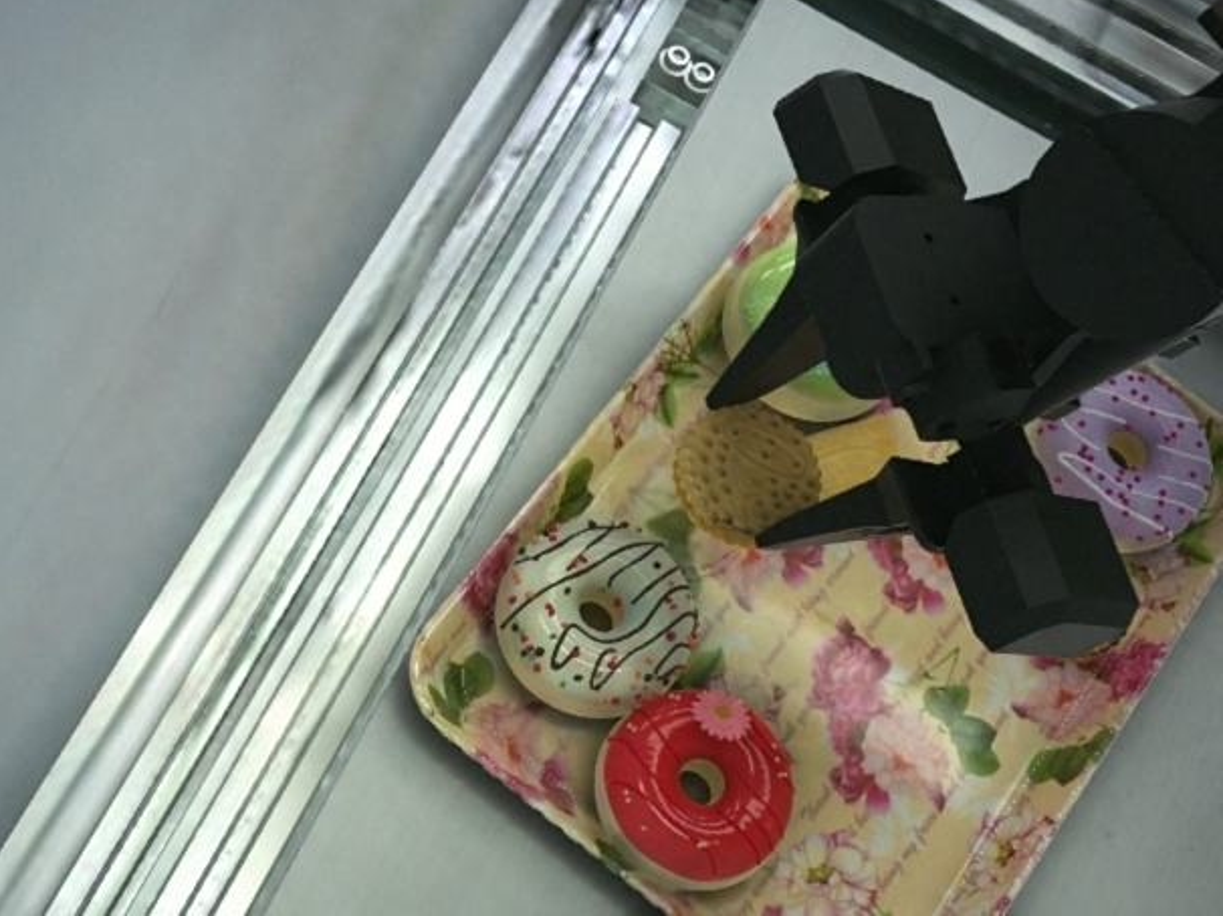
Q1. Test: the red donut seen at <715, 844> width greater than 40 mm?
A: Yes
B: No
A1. A: Yes

